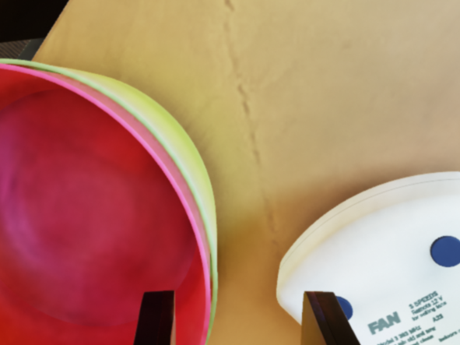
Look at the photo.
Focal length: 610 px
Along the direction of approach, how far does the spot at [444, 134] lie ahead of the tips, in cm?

about 5.8 centimetres

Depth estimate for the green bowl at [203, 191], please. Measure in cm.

about 17.4 centimetres

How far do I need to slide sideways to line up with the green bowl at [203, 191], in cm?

left: 0.7 centimetres

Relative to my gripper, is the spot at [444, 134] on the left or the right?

right

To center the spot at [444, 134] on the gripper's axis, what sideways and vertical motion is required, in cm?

right: 6.8 centimetres / up: 3.4 centimetres

